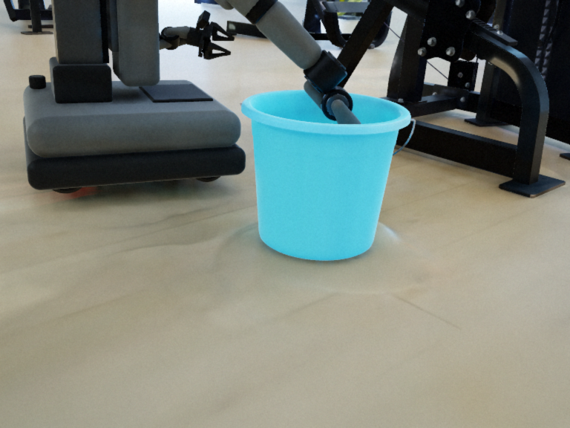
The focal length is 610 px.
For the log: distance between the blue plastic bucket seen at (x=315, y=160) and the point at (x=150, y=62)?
0.59 m
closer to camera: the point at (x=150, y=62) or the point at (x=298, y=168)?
the point at (x=298, y=168)
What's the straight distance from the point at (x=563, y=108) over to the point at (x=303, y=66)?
1.24 m
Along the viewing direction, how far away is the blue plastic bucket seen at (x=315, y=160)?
1.07 m
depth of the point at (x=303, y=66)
1.10 m
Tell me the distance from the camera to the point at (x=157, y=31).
1.43 m
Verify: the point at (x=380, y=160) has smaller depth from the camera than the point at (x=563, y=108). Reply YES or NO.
YES
